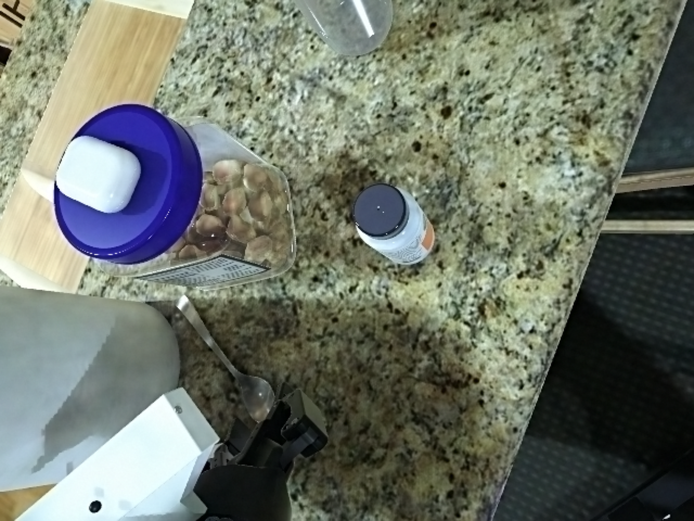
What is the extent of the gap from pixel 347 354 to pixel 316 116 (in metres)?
0.242

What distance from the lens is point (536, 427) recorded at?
4.107ft

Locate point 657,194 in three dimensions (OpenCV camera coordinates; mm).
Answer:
(812, -171, 1245)

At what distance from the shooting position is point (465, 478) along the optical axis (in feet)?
1.287

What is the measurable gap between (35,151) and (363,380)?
659mm

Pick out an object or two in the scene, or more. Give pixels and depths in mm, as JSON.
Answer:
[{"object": "metal utensil", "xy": [253, 389], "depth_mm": 463}, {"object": "small white case", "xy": [117, 168], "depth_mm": 308}]

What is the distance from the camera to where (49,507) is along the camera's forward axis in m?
0.263

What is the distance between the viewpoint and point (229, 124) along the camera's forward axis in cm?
52.3

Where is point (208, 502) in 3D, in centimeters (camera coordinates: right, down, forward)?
(-8.2, 14.2, 28.1)

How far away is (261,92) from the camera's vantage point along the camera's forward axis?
0.516 m

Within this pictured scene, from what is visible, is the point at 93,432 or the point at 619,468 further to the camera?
the point at 619,468

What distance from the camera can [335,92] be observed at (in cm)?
48.7

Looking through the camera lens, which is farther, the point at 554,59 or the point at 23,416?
the point at 554,59

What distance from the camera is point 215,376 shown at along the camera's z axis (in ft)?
1.578

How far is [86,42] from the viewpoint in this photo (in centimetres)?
74.9

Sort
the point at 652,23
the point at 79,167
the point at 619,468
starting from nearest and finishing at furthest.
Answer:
the point at 79,167 < the point at 652,23 < the point at 619,468

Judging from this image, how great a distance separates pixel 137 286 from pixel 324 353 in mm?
235

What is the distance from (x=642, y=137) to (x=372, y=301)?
531 mm
